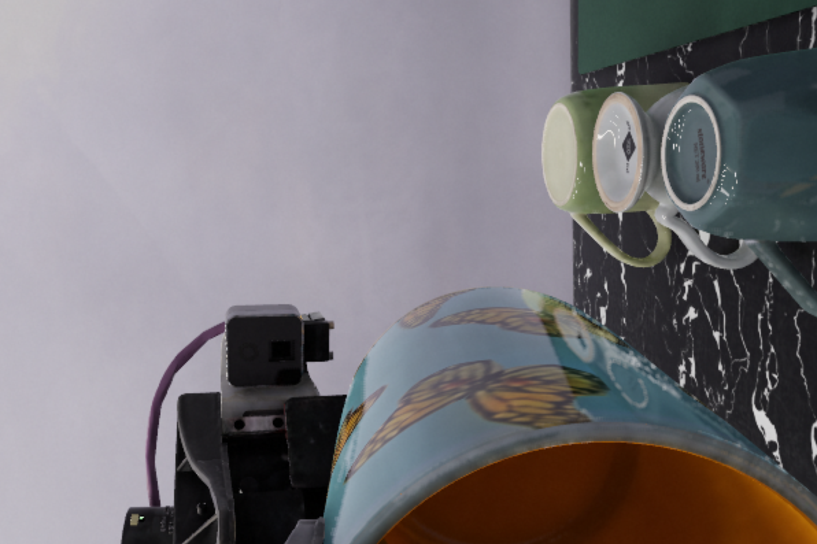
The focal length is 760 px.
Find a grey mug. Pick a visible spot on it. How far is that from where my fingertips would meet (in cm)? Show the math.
Where the fingertips would meet: at (337, 519), depth ≈ 13.6 cm
Grey mug: at (764, 159), depth ≈ 28.4 cm
Ahead = object depth - fingertip depth = 28.4 - 13.6 = 14.8 cm
Right of the fingertips ≈ 15.8 cm
Down from the fingertips ≈ -9.3 cm
Distance = sqrt(ahead^2 + right^2 + down^2) = sqrt(14.8^2 + 15.8^2 + (-9.3)^2) = 23.6 cm
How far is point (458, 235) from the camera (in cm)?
81.0
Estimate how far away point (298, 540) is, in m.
0.124
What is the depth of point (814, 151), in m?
0.280
